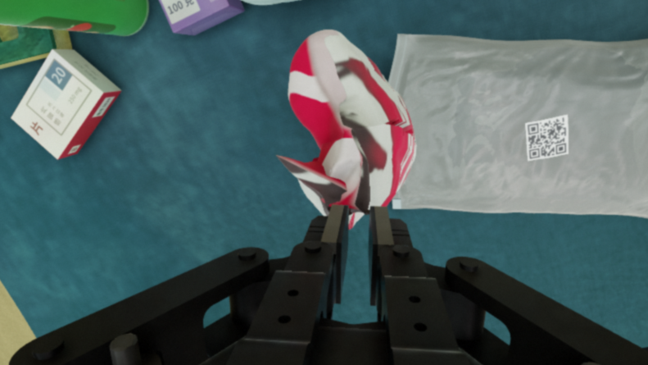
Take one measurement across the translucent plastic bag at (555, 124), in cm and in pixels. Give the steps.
Actual size ≈ 17.0 cm
Endpoints: (554, 39), (558, 213)
Apparent size = √((558 - 554)² + (213 - 39)²) = 174 px
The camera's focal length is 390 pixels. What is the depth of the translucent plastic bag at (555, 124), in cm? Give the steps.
Depth = focal length · actual size / apparent size = 390 · 17.0 / 174 = 38.1 cm
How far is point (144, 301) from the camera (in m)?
0.089
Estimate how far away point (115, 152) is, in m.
0.479
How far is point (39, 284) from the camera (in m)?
0.554
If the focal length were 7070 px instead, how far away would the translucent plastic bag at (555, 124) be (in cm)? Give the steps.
Depth = focal length · actual size / apparent size = 7070 · 17.0 / 174 = 690.7 cm
